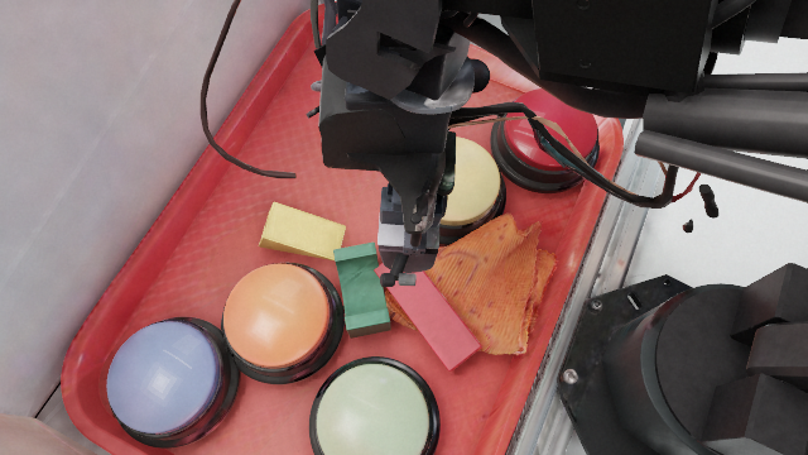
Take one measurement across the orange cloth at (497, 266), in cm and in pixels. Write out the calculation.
Physical size: about 7.8 cm
Edge pixels: (473, 231), (535, 322)
Size in the image = sqrt((535 - 473)^2 + (322 - 231)^2) = 110 px
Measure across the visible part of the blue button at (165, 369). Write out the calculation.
Physical size: about 8.3 cm
Edge pixels: (145, 326), (199, 439)
Size in the image = sqrt((199 - 145)^2 + (439 - 326)^2) = 125 px
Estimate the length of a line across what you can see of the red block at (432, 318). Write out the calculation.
Physical size: about 2.9 cm
Edge pixels: (418, 330), (450, 305)
Size in the image = sqrt((450 - 418)^2 + (330 - 305)^2) = 41 px
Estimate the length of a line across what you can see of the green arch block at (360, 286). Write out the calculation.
Physical size: about 6.4 cm
Edge pixels: (353, 246), (370, 334)
Size in the image = sqrt((370 - 353)^2 + (334 - 246)^2) = 90 px
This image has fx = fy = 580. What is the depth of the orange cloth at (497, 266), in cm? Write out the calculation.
Depth = focal length * physical size / size in the image = 580 * 7.8 / 110 = 41.1 cm
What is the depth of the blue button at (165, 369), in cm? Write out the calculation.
Depth = focal length * physical size / size in the image = 580 * 8.3 / 125 = 38.5 cm
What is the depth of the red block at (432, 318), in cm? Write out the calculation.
Depth = focal length * physical size / size in the image = 580 * 2.9 / 41 = 41.0 cm
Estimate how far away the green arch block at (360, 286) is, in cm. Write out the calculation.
Depth = focal length * physical size / size in the image = 580 * 6.4 / 90 = 41.2 cm
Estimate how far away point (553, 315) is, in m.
0.411
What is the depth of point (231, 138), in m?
0.469
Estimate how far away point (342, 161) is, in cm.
25.5
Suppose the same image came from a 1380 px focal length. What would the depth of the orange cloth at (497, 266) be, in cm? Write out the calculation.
Depth = focal length * physical size / size in the image = 1380 * 7.8 / 110 = 97.9 cm
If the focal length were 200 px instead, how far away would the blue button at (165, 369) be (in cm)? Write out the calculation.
Depth = focal length * physical size / size in the image = 200 * 8.3 / 125 = 13.3 cm
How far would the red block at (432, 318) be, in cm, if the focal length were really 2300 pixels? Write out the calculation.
Depth = focal length * physical size / size in the image = 2300 * 2.9 / 41 = 162.7 cm
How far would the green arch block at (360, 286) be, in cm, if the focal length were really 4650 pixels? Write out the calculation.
Depth = focal length * physical size / size in the image = 4650 * 6.4 / 90 = 330.7 cm
